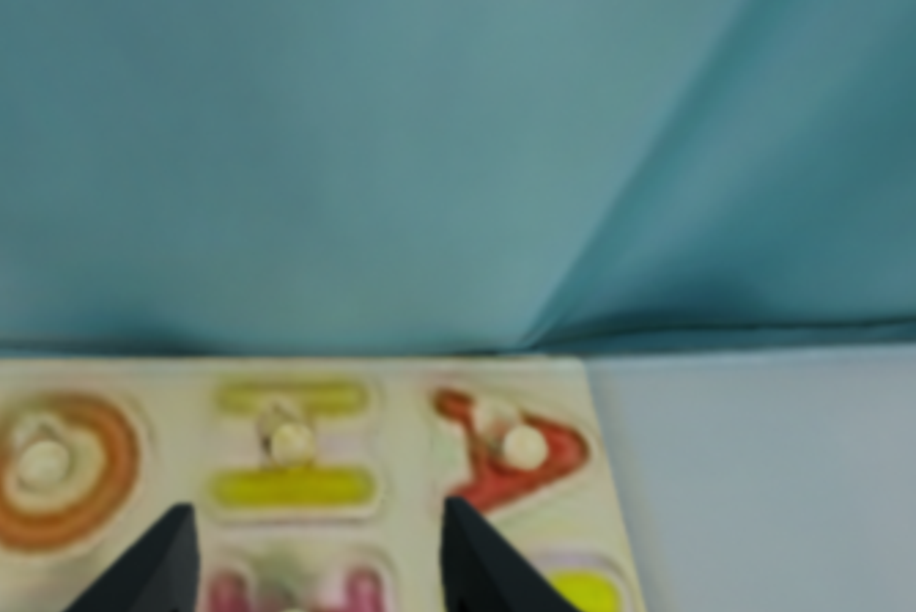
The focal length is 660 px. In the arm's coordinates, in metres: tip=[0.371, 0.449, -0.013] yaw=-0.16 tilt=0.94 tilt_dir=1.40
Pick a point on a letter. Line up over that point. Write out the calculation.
Letter: at (497, 445)
Spot straight below the gripper: (321, 566)
Error right in the picture ≈ 0.043 m
Error up in the picture ≈ 0.026 m
Picture right, in the arm's axes = (cos(yaw), sin(yaw)) = (cos(-0.16), sin(-0.16)) = (0.987, -0.159)
Picture up, in the arm's axes = (-sin(yaw), cos(yaw)) = (0.159, 0.987)
Move = error right × picture right + error up × picture up = 0.043 × (0.987, -0.159) + 0.026 × (0.159, 0.987) = (0.047, 0.019) m
Target = tip + move = (0.371, 0.449) + (0.047, 0.019) = (0.418, 0.468) m
Length of the move = √(0.047² + 0.019²) = 0.051 m
Already lined up (within 0.02 m)? 0.051 ≥ 0.02, so no
